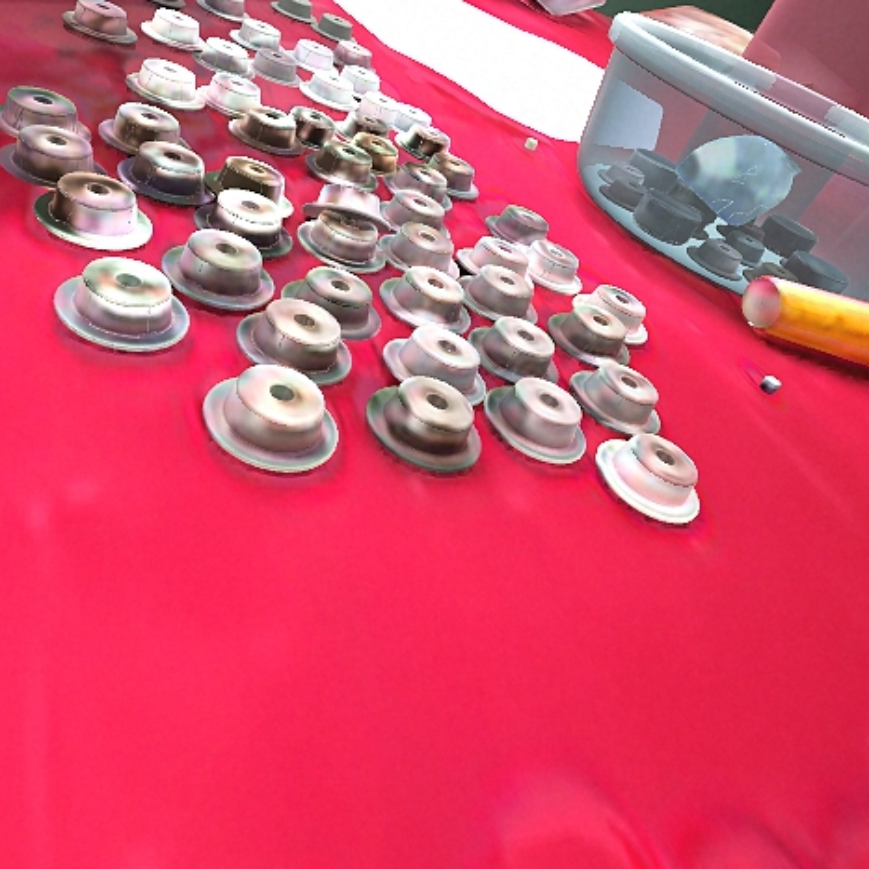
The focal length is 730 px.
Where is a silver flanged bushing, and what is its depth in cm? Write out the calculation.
Location: (430, 412)
Edges: (372, 395), (481, 450)
Size in pixels = √((481 - 372)² + (450 - 395)²) = 122 px
Physical size ≈ 3.3 cm
Depth = focal length · physical size / size in pixels = 730 · 3.3 / 122 = 19.7 cm
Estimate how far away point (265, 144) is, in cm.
31.0
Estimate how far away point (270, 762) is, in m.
0.118
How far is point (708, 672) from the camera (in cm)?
16.9
